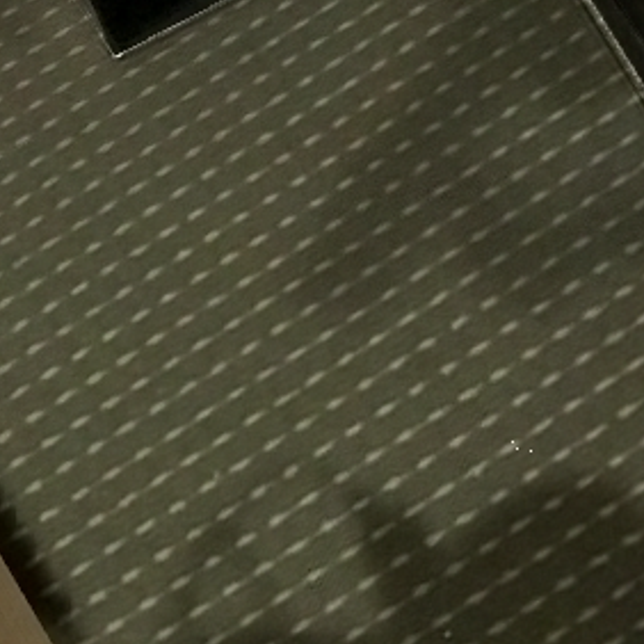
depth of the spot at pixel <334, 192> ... 1.38 meters.
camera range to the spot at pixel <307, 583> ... 1.24 meters.
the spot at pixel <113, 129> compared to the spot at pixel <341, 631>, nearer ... The spot at pixel <341, 631>.
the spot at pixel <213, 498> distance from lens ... 1.28 meters.
